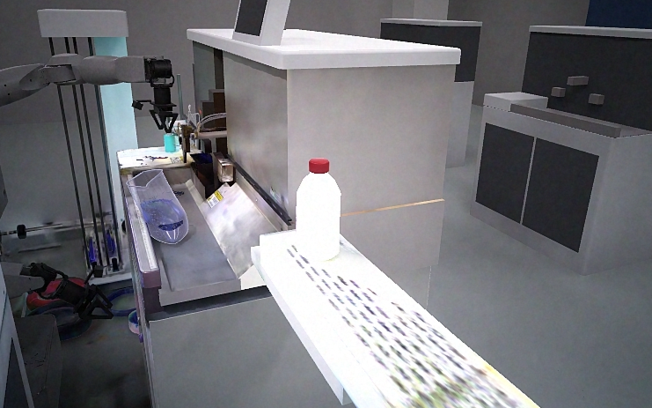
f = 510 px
Prompt: Tell me how far into the scene the grey trough at (x=201, y=188) sits, measured from the camera.
Response: 1.61 metres

Prompt: Tell me how far into the scene the spot at pixel (x=100, y=325) sits, measured from the camera.
Response: 2.34 metres

Prompt: Tell me how far into the scene the spot at pixel (x=179, y=78) sits, measured from the camera.
Response: 2.67 metres

Prompt: Tell me how far into the scene the spot at pixel (x=257, y=370) sits, measured from the camera.
Response: 1.27 metres

